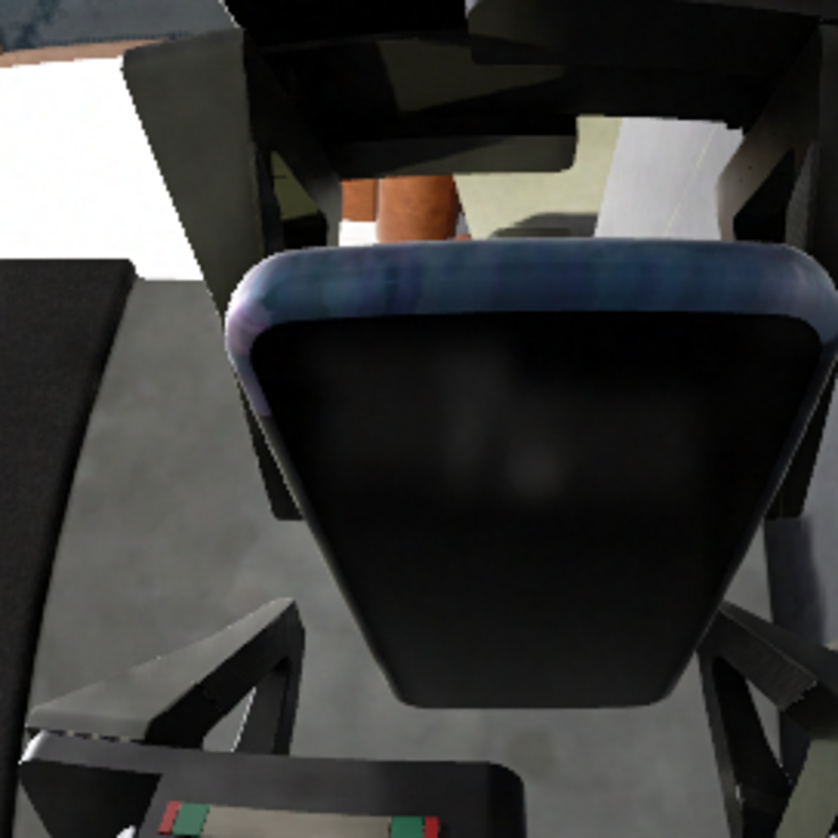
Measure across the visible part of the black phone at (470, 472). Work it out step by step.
Real size ≈ 7.4 cm
Edges: (280, 472), (784, 472)
Size in pixels = 784 − 280 = 504 px
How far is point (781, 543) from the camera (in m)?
0.405
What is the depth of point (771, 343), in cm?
8.3
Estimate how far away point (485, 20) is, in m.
0.095
